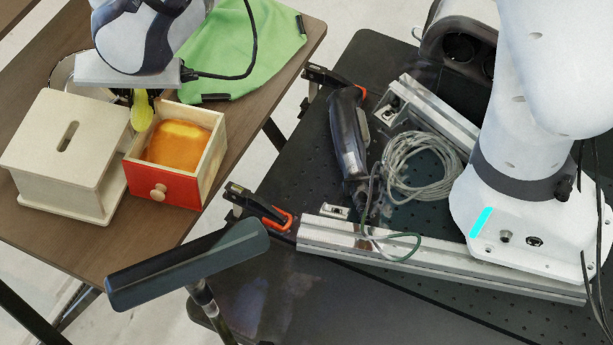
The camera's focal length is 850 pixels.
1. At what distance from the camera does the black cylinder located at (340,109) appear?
1.29 metres
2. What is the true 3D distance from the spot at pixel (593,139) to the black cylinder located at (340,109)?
0.39 metres
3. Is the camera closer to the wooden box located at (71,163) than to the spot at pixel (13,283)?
yes
